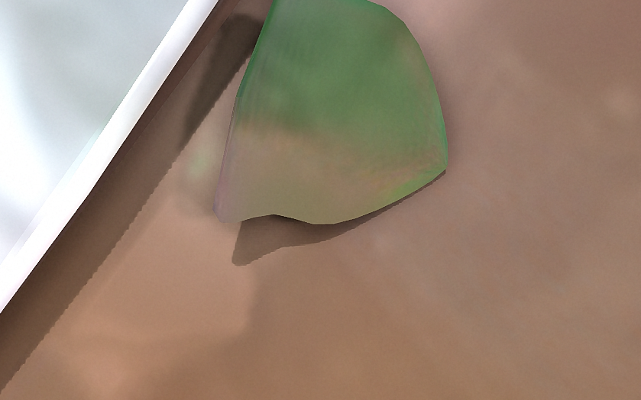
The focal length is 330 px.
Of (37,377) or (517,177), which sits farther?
(37,377)

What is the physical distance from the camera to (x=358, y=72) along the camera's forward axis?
3.02 inches

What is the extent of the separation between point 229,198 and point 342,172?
2.8cm

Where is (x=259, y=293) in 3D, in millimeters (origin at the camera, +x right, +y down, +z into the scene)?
(-17, 26, 90)

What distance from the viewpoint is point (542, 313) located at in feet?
0.254

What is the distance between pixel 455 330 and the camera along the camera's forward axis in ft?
0.264

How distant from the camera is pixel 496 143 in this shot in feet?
0.268

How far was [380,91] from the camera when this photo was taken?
0.077 m

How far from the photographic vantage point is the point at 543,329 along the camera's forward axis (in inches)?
3.04

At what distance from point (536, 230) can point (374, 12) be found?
0.207 feet

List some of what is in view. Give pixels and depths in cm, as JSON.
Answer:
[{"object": "loose leaf", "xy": [365, 81], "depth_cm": 7.7}]

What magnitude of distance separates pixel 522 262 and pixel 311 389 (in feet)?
0.203

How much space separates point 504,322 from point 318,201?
2.08 inches

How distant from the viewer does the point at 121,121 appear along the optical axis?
0.083 metres

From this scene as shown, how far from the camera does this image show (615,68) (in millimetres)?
78

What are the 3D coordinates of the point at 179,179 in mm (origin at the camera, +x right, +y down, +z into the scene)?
(-43, -6, 96)

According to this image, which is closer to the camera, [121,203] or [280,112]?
[280,112]
